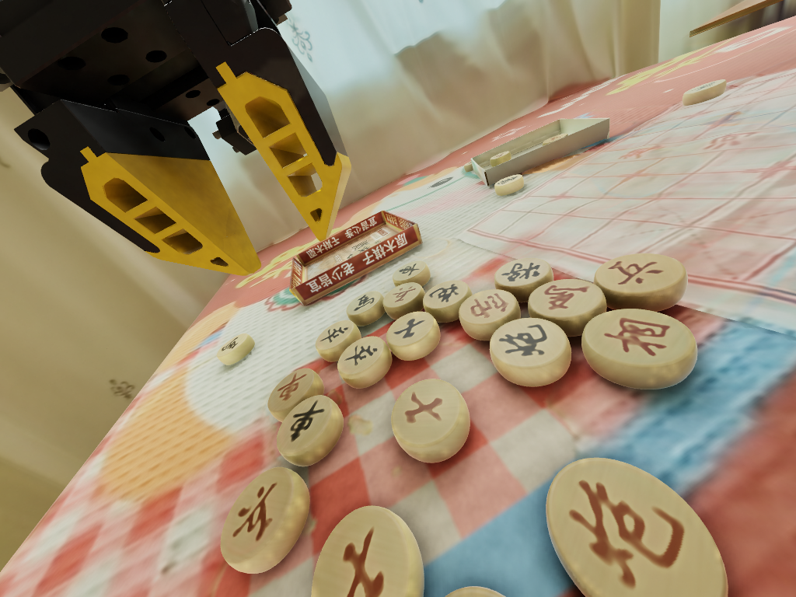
> Please tell me the depth of the red advisor chess disc at column 428, row 424 as seen from the camera. Answer in cm. No need to be exact. Write numbers in words.
eight centimetres
